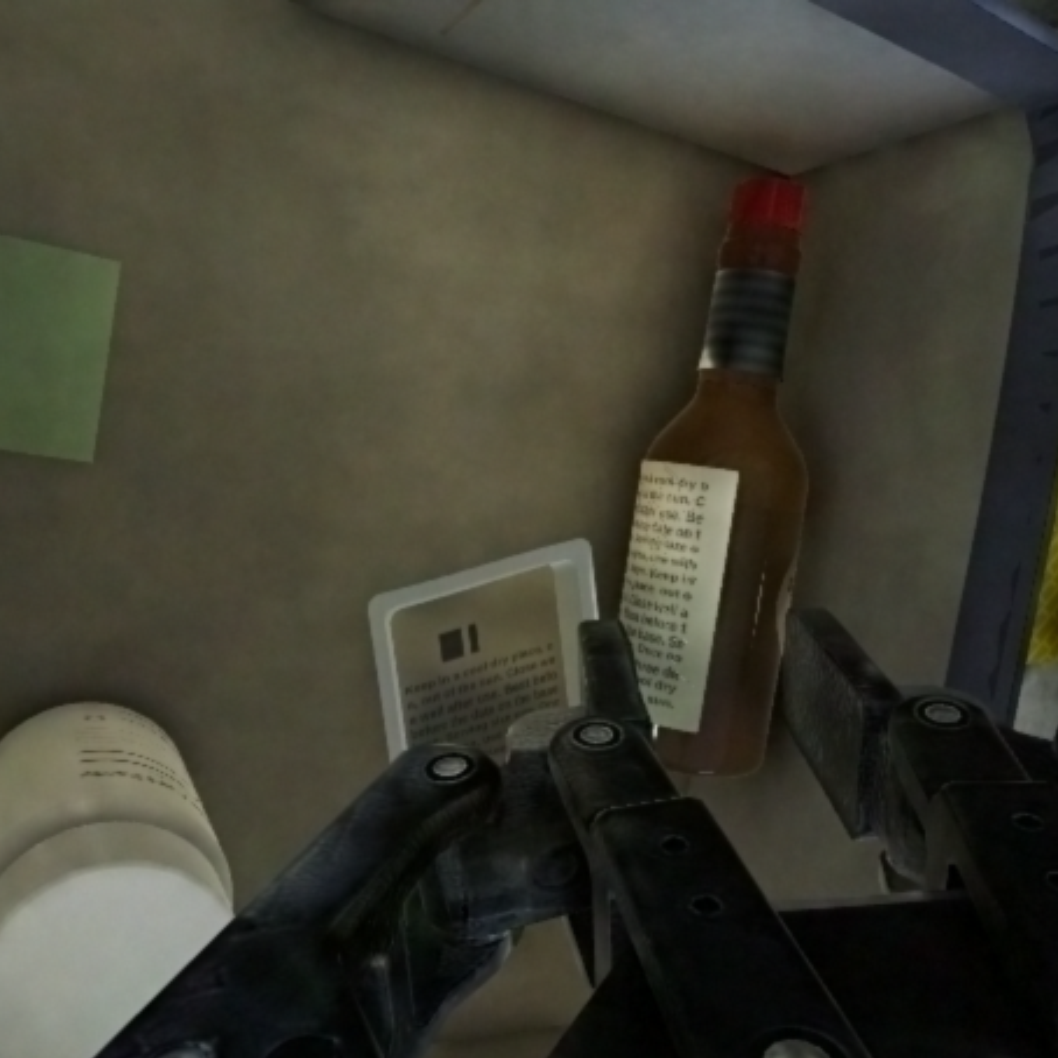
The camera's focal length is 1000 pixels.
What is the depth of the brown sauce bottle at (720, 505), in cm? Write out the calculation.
Actual size: about 16.3 cm
Edge pixels: (681, 773), (762, 223)
Apparent size = sqrt((762 - 681)^2 + (773 - 223)^2) = 556 px
Depth = focal length * actual size / apparent size = 1000 * 16.3 / 556 = 29.3 cm
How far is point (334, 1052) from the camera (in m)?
0.078
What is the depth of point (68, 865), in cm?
17.5
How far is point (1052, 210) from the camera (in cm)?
25.3
